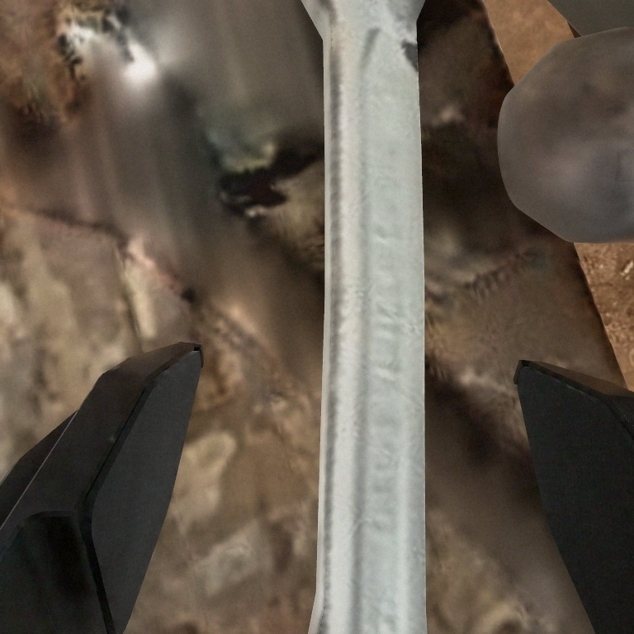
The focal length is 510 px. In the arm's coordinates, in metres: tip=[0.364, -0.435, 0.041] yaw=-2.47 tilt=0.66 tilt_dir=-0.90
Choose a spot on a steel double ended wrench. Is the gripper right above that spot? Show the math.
Steel double ended wrench: pixel (373, 164)
Spot straight below the gripper: (361, 363)
Gap right in the image ≈ -0.001 m
Gap up in the image ≈ 0.043 m
Image right, in the arm's axes = (cos(yaw), sin(yaw)) = (cos(-2.47), sin(-2.47)) = (-0.783, -0.622)
Image up, in the arm's axes = (-sin(yaw), cos(yaw)) = (0.622, -0.783)
Move = gap right × image right + gap up × image up = -0.001 × (-0.783, -0.622) + 0.043 × (0.622, -0.783) = (0.028, -0.033) m
Goal = tip + move = (0.364, -0.435) + (0.028, -0.033) = (0.392, -0.468) m
Distance to move = √(0.028² + (-0.033)²) = 0.043 m
Lined up (within 0.02 m)? 0.043 ≥ 0.02, so no
